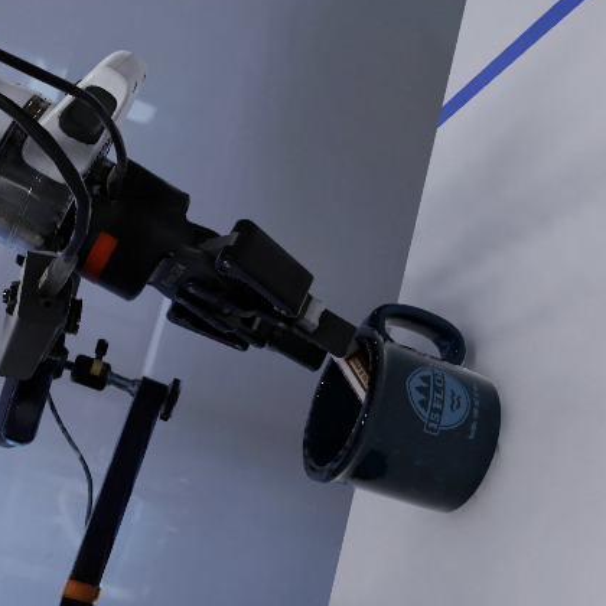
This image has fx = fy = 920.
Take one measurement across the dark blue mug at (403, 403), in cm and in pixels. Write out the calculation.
Actual size: about 12.9 cm
Edge pixels: (317, 382), (500, 428)
Size in pixels = sqrt((500 - 317)^2 + (428 - 382)^2) = 189 px
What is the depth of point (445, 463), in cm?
55.4
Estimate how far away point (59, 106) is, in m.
0.484
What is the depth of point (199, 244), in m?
0.526
